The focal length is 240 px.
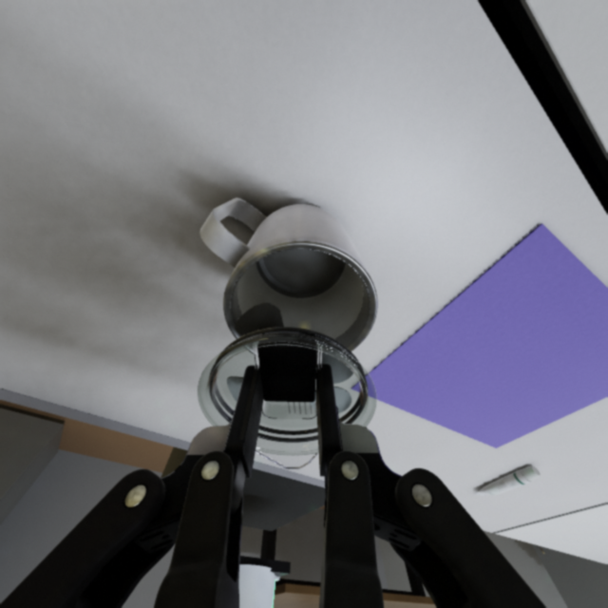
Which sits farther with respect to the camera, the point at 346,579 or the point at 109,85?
the point at 109,85

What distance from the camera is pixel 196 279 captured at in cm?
23.0

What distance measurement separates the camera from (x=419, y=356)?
0.950 feet

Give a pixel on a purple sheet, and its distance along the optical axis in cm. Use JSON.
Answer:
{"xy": [466, 356], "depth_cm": 29.0}

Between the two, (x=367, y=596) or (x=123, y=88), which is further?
(x=123, y=88)

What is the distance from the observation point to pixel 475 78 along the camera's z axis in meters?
0.151

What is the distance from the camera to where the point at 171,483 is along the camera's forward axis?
2.81 inches

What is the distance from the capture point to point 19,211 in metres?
0.193

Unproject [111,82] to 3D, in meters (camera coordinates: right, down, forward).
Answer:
(-0.122, -0.140, 0.150)

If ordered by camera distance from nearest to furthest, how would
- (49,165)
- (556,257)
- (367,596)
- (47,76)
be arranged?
1. (367,596)
2. (47,76)
3. (49,165)
4. (556,257)

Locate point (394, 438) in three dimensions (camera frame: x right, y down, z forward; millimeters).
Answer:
(154, 228, 405)

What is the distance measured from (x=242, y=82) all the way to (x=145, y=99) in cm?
6.5

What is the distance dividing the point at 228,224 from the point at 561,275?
1.034 ft

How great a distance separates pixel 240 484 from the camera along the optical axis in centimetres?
8.0

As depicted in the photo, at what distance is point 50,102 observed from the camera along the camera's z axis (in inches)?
6.12

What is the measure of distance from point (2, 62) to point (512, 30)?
15.47 inches

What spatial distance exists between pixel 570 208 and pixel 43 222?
17.22 inches

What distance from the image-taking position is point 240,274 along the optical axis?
12.3cm
